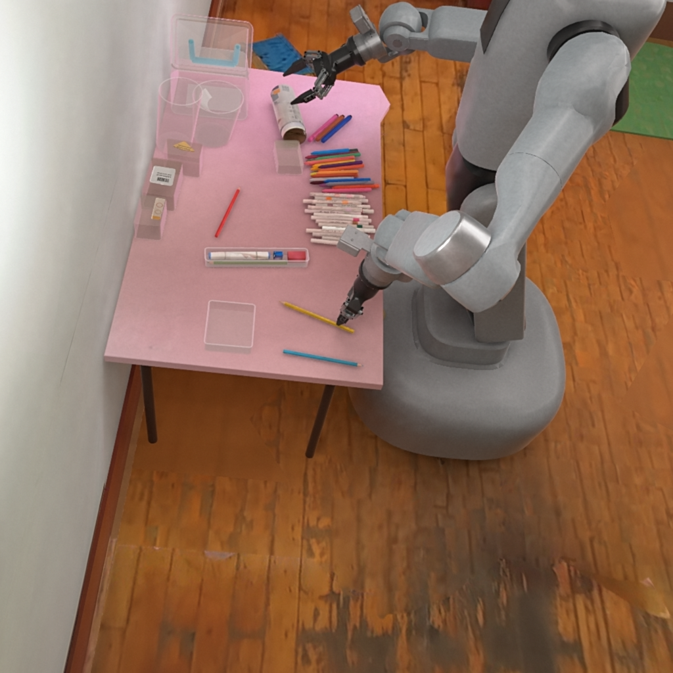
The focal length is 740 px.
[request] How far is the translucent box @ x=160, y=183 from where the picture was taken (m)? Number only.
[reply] 1.63
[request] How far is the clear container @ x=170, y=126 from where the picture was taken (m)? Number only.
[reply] 1.66
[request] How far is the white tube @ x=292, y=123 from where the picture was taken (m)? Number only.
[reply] 1.79
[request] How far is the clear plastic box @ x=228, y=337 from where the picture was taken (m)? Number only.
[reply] 1.48
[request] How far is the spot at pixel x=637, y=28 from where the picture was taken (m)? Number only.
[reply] 1.07
